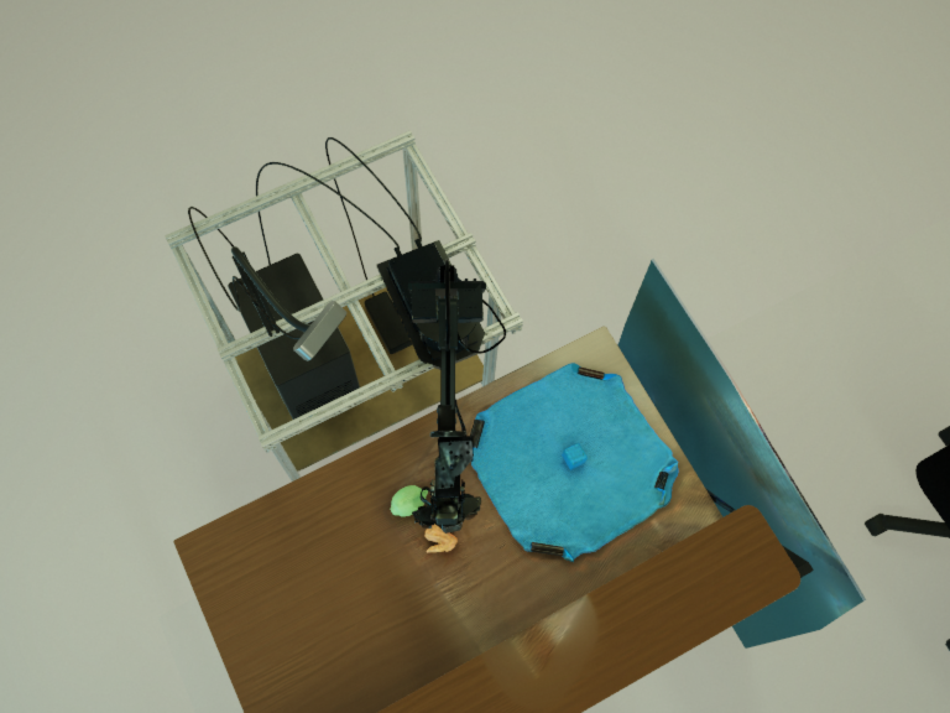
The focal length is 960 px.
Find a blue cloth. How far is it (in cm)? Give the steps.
Location: (537, 464)
Endpoints: (494, 507), (644, 417)
Size in pixels = √((644 - 494)² + (507 - 417)²) = 175 px
Actual size ≈ 29.0 cm
Depth = focal length × actual size / size in pixels = 960 × 29.0 / 175 = 159.1 cm
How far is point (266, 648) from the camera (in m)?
1.441
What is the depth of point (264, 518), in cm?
151.3
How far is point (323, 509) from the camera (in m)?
1.520
